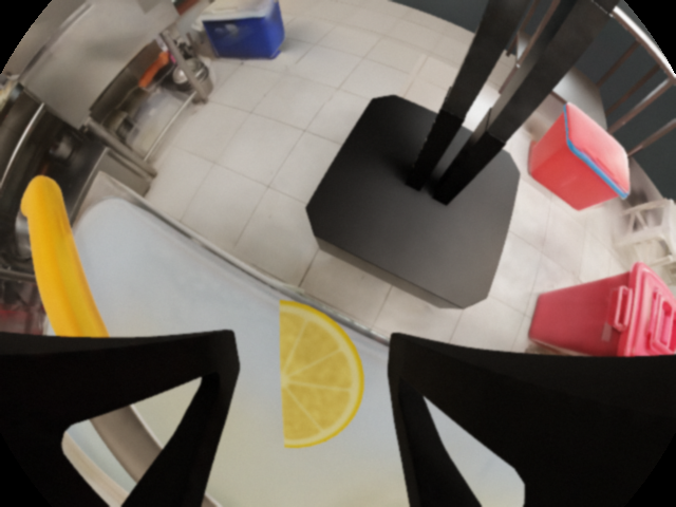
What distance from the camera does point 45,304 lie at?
0.215 feet

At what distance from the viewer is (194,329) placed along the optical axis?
0.288 feet

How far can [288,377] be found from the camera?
7.8 cm

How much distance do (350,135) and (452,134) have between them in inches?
16.10

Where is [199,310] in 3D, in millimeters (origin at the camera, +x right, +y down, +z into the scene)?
(-53, 21, 89)

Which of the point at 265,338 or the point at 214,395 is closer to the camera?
the point at 214,395

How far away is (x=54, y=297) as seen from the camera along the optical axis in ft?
0.21

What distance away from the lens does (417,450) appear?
45 mm

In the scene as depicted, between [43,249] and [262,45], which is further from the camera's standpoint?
[262,45]

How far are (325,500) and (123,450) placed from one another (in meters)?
0.10

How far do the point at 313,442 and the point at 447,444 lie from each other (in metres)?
0.05

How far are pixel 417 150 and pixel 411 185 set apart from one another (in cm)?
14.2

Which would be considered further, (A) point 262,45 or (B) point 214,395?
(A) point 262,45

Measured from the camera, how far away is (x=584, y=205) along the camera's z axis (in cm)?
90.9

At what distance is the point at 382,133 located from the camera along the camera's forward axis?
31.35 inches

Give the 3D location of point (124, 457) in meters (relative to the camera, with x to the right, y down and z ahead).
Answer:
(-0.102, 0.097, 0.068)

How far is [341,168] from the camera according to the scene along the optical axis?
0.78 metres

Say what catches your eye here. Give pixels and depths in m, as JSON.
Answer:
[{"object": "blue container", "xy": [236, 35], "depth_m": 0.963}, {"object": "red bin", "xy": [571, 143], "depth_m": 0.681}, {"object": "pink bin", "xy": [601, 306], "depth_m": 0.524}, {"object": "white stool", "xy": [634, 239], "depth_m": 0.791}, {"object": "large knife", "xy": [55, 270], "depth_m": 0.068}]
